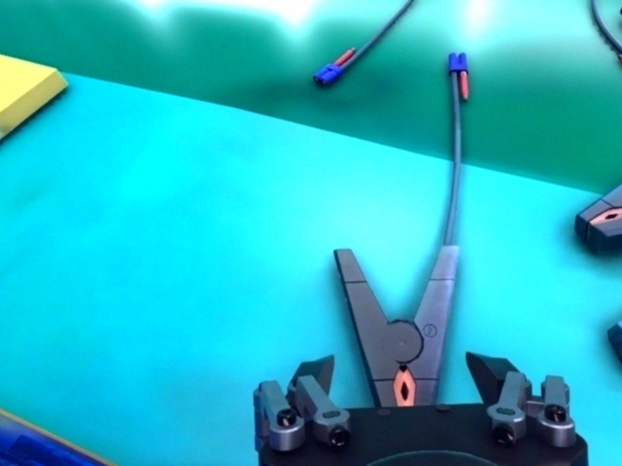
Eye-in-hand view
planar TCP move to the point at (615, 391): 0.130 m right and 0.023 m down
the point at (185, 319) lateral side relative to the gripper: left
end effector to the point at (202, 285) axial: 0.055 m
claw alignment to the point at (202, 285): 0.142 m left and 0.033 m up
end effector approach distance the point at (185, 319): 0.041 m
